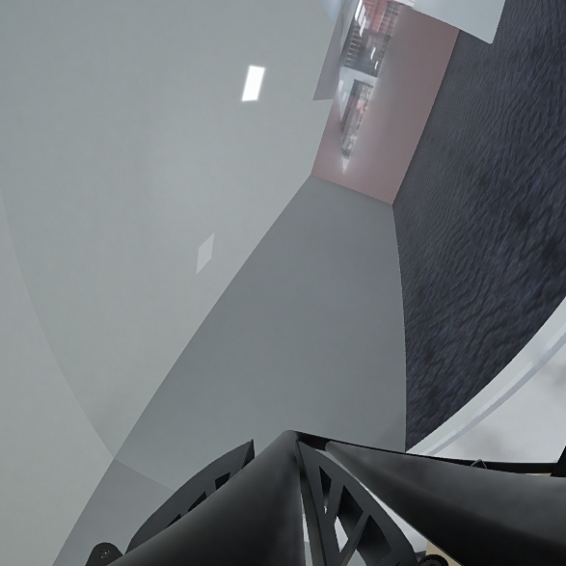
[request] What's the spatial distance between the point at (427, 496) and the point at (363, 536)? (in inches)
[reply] 0.9 in
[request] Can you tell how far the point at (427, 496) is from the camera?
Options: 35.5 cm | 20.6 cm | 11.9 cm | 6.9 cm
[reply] 6.9 cm
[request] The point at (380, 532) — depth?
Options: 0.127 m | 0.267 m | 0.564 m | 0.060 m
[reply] 0.060 m
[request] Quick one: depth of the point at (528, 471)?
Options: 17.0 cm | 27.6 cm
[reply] 27.6 cm
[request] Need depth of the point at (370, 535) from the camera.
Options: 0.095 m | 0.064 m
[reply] 0.064 m
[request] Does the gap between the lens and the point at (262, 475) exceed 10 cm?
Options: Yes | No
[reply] No
